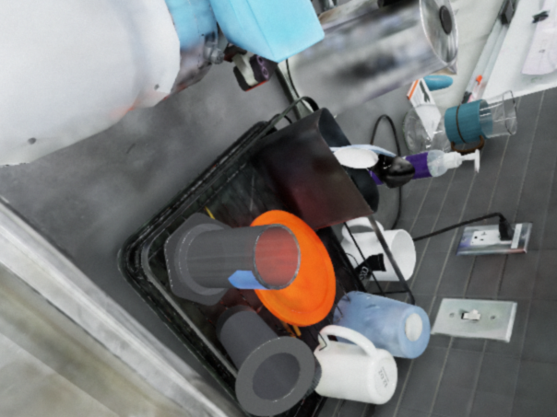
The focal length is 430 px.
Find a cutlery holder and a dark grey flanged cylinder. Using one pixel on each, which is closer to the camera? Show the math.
Cutlery holder: at (325, 186), depth ≈ 55.0 cm
Dark grey flanged cylinder: at (277, 368), depth ≈ 46.3 cm
Depths: 46.3 < 55.0
Closer to the camera: dark grey flanged cylinder
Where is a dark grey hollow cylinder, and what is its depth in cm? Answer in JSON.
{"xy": [227, 256], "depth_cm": 41.2}
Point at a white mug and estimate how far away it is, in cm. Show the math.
Position in the image: (349, 376)
Edges: (350, 399), (360, 333)
Apparent size = √((360 − 350)² + (399 − 333)²) = 67 px
True size ≈ 9.2 cm
Depth = focal length × true size / apparent size = 430 × 9.2 / 67 = 59.0 cm
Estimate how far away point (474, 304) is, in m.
0.654
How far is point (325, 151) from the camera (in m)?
0.509
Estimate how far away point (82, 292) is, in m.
0.439
